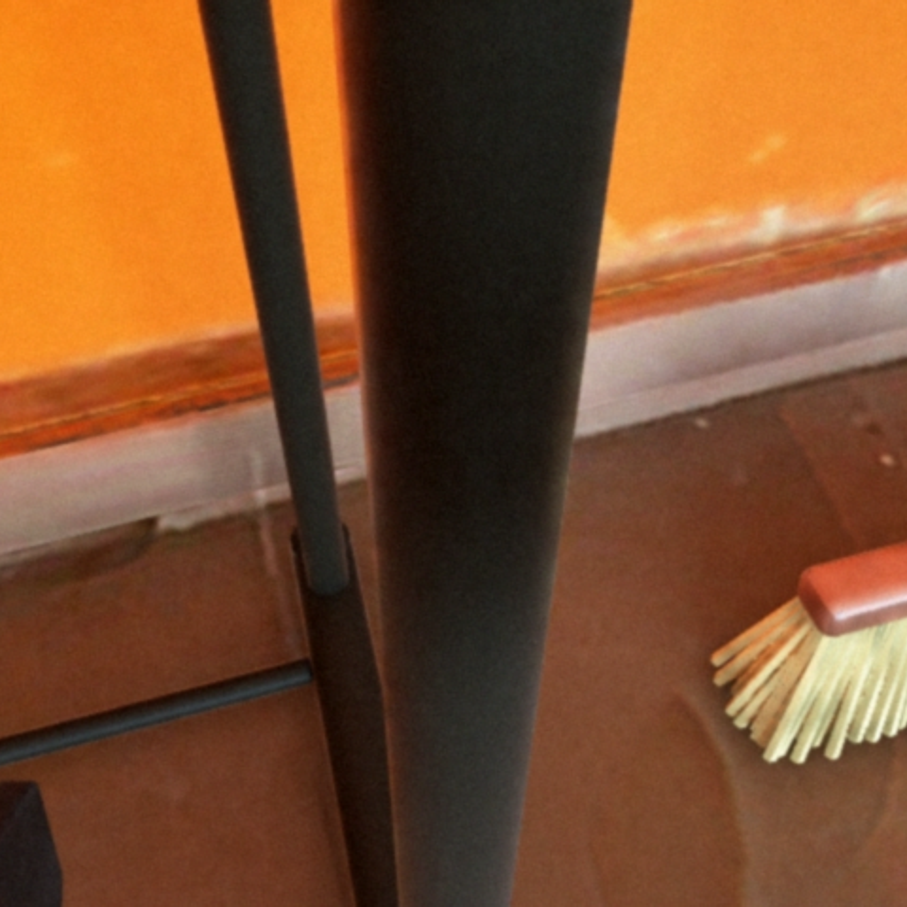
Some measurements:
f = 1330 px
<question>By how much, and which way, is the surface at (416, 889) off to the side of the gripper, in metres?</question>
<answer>left: 0.018 metres</answer>
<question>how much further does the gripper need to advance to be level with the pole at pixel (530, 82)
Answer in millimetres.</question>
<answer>about 21 millimetres</answer>
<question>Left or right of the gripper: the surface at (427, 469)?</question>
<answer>left</answer>
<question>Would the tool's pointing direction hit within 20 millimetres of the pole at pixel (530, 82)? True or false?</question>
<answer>false</answer>
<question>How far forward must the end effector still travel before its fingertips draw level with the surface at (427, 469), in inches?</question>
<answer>about 1.4 inches</answer>
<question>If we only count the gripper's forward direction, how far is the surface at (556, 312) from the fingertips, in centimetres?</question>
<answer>about 3.0 centimetres</answer>
